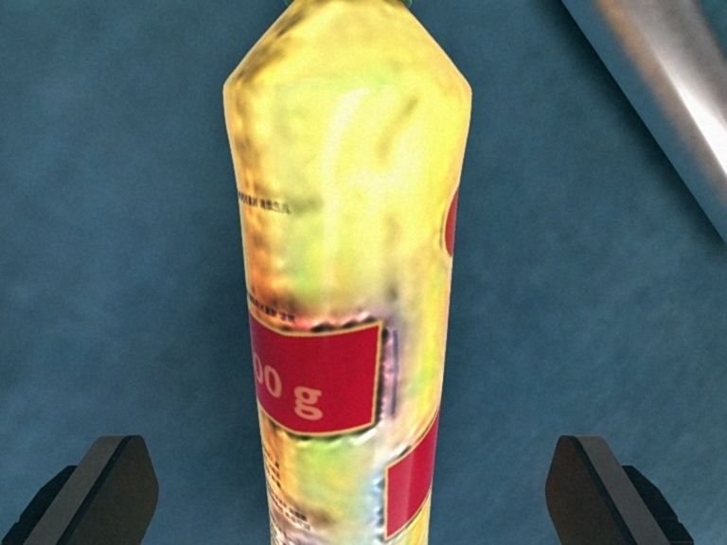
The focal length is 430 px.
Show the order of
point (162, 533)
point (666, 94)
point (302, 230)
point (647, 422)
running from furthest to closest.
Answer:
point (647, 422)
point (162, 533)
point (666, 94)
point (302, 230)

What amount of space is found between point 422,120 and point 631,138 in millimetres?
127

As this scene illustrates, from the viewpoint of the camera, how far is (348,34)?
0.278 feet

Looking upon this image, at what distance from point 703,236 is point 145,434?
0.25 metres

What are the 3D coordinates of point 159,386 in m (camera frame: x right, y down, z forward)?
(-0.076, 0.043, 0.160)

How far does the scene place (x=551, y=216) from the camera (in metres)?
0.17

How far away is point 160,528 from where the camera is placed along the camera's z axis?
18.4 centimetres

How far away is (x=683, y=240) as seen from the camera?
0.19m

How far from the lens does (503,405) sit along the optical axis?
0.20m

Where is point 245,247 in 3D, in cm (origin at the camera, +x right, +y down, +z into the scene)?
(-3.0, -0.6, 11.0)

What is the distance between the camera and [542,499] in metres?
0.24

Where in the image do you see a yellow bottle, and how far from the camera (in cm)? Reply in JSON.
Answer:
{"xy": [397, 107], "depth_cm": 8.4}

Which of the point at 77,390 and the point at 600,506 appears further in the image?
the point at 77,390

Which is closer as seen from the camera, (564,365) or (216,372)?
(216,372)

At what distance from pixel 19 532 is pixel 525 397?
0.19 m

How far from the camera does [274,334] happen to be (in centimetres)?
10.8

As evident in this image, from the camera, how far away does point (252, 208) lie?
0.10 metres

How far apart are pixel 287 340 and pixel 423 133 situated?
58mm
